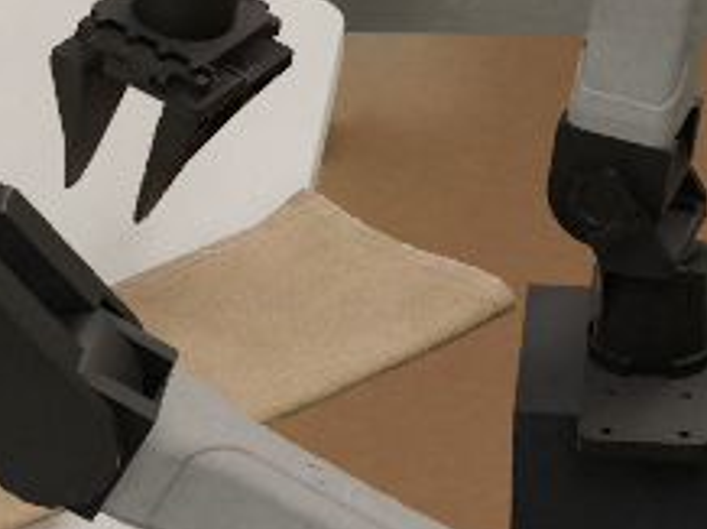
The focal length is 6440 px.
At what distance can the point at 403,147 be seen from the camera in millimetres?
5329

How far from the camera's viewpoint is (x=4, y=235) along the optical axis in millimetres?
2874

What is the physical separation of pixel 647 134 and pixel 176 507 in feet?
1.72

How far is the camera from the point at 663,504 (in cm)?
337.0

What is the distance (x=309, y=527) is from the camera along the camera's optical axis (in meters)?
2.87

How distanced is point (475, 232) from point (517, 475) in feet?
6.02

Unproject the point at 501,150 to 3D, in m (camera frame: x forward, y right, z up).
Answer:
(5.324, 0.122, 0.094)

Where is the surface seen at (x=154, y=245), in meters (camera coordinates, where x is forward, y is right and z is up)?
(3.503, -0.109, 0.011)

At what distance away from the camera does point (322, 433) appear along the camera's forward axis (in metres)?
4.91

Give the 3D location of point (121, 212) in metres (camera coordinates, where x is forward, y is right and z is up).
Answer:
(3.536, -0.127, 0.028)

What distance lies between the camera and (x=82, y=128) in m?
3.41

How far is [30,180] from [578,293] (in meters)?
0.32

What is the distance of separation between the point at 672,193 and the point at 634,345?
3.35 inches

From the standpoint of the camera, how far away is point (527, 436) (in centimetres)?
335.7

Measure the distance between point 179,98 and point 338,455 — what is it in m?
1.53

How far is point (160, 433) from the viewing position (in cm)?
285.4

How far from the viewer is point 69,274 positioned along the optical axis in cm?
288.4
